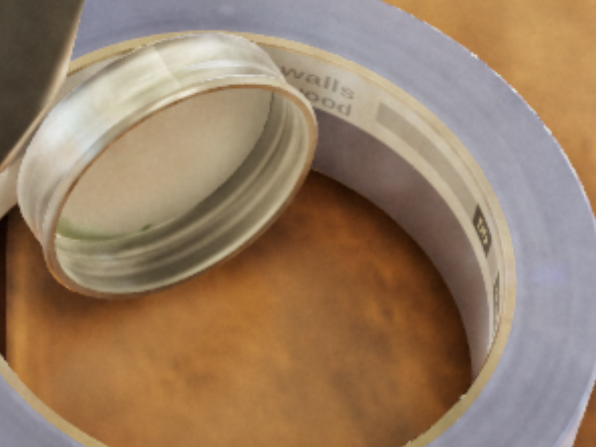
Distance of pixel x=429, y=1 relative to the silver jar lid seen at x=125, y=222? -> Measured in 3D, the distance from the silver jar lid seen at x=125, y=222 to pixel x=429, y=1 is 0.072 metres.
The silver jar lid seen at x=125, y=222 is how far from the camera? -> Measured from the camera, the silver jar lid seen at x=125, y=222 is 0.651 metres away.
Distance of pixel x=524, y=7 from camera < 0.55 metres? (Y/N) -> N
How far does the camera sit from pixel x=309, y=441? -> The z-distance from the camera to pixel x=309, y=441 is 0.640 metres.
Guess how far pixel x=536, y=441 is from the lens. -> In this image, the depth of pixel x=536, y=441 is roughly 0.612 metres.
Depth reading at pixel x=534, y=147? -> Seen from the camera, pixel x=534, y=147 lies at a depth of 0.643 metres.
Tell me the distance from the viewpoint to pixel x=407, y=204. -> Pixel x=407, y=204 appears at a camera distance of 0.658 metres.
